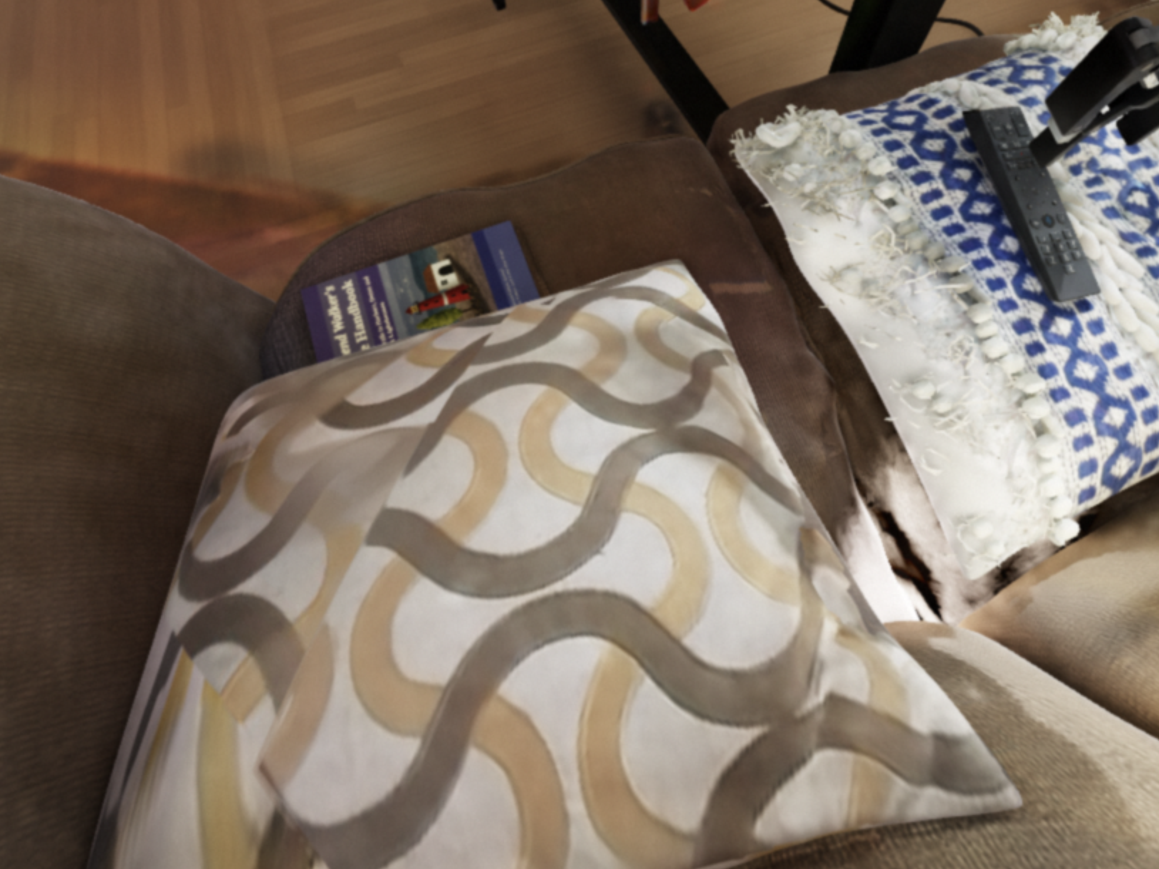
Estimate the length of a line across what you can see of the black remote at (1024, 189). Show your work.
Actual size: about 17.1 cm
Endpoints: (989, 108), (1073, 299)
Size in the image = sqrt((1073 - 989)^2 + (299 - 108)^2) = 209 px
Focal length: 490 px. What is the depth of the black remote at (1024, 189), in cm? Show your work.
Depth = focal length * actual size / size in the image = 490 * 17.1 / 209 = 40.1 cm
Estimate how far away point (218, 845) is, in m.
0.22
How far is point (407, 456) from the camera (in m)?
0.31
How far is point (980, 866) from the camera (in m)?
0.21
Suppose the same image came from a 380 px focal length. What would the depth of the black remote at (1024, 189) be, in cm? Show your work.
Depth = focal length * actual size / size in the image = 380 * 17.1 / 209 = 31.1 cm
